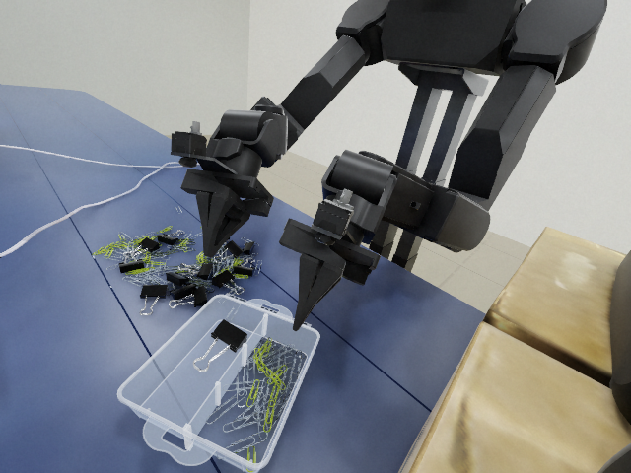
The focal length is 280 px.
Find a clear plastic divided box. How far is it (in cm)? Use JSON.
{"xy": [165, 406], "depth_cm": 28.0}
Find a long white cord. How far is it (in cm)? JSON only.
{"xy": [13, 248], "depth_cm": 39.7}
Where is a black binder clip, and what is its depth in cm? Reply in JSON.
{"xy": [233, 338], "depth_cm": 34.8}
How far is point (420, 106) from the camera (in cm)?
76.6
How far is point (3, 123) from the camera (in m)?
1.026
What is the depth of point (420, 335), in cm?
42.1
